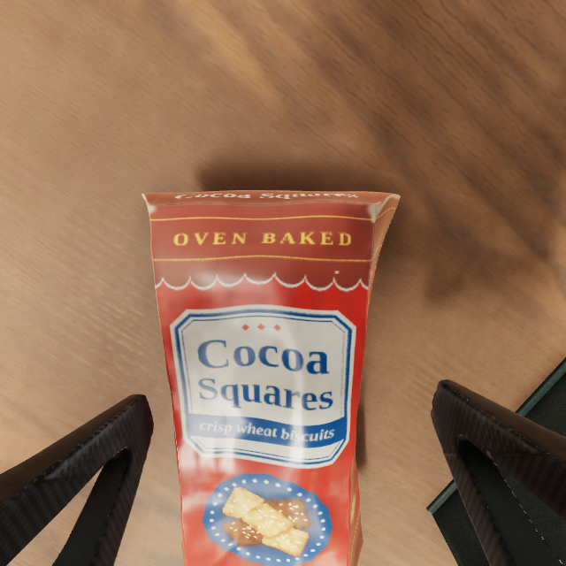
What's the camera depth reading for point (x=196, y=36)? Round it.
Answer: 11 centimetres.
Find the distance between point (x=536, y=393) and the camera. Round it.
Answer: 14 centimetres.
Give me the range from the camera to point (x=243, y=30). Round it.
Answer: 11 centimetres.
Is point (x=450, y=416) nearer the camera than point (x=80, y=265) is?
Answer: Yes.
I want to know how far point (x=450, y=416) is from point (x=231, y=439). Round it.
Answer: 6 centimetres.
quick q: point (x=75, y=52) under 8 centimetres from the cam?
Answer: No.
